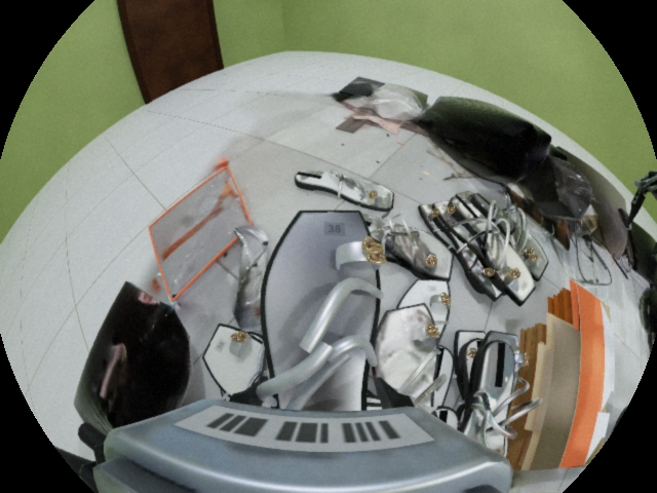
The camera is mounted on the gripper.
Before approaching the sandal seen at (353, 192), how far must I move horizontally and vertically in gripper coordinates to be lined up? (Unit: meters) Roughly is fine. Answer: right: 0.06 m, up: 0.20 m
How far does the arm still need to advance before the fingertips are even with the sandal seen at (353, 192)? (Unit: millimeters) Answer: 395 mm
